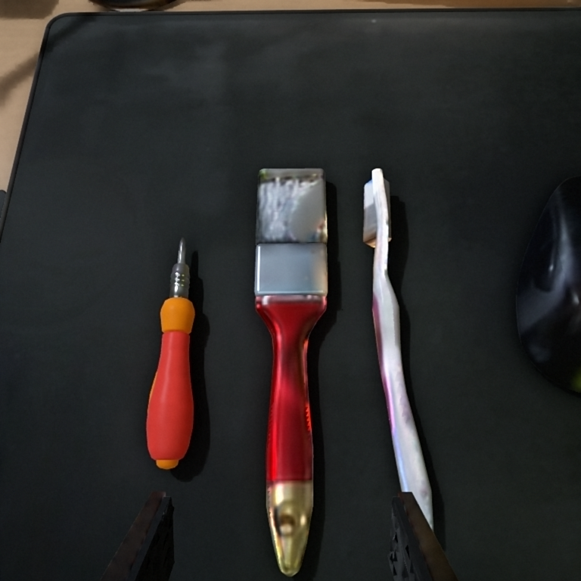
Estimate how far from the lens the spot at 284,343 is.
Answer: 22.6cm
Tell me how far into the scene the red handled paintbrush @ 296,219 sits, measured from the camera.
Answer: 24.8cm
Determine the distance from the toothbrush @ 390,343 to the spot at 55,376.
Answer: 16.7cm
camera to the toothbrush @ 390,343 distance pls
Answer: 22.6cm
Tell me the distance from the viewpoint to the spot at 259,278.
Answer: 23.6cm
